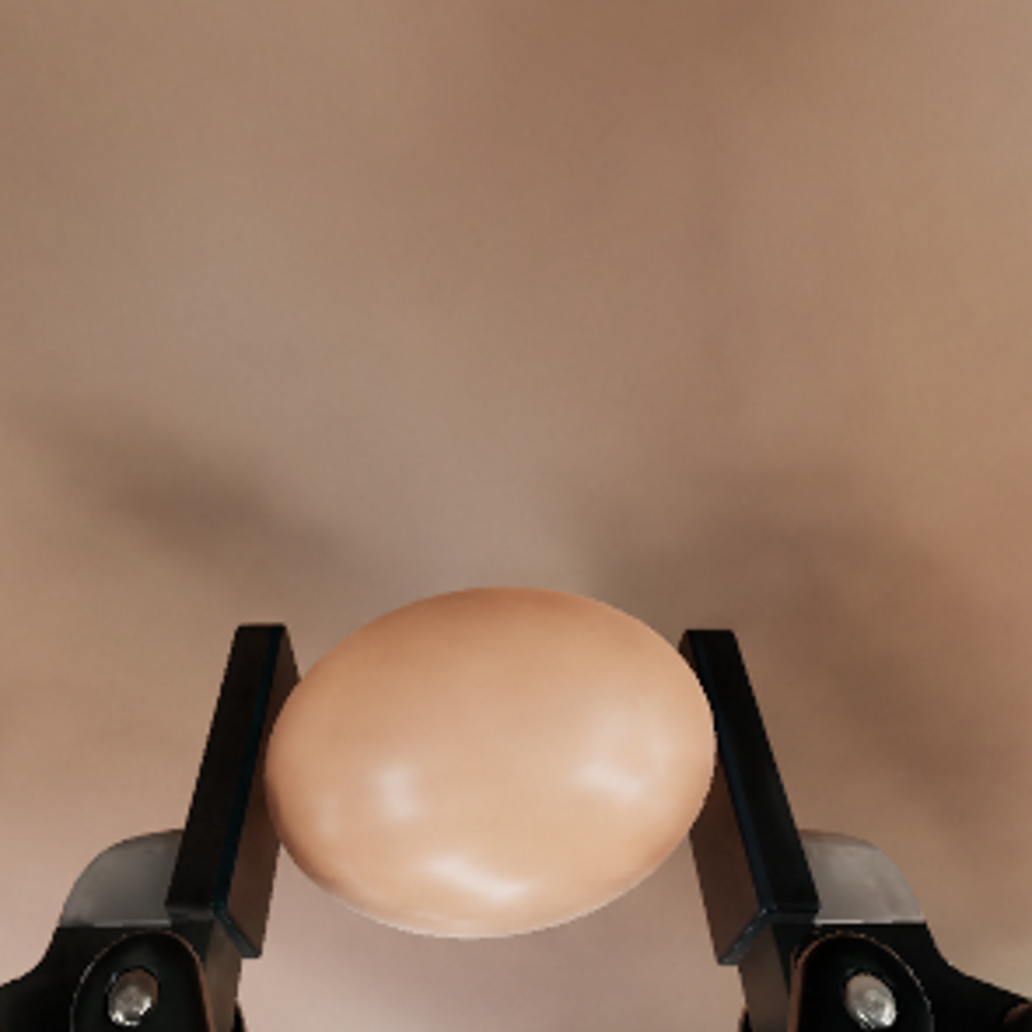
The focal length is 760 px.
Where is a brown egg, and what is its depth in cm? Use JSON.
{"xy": [488, 830], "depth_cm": 8.2}
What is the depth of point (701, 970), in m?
0.349
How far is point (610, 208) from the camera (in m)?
0.157
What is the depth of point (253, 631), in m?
0.109
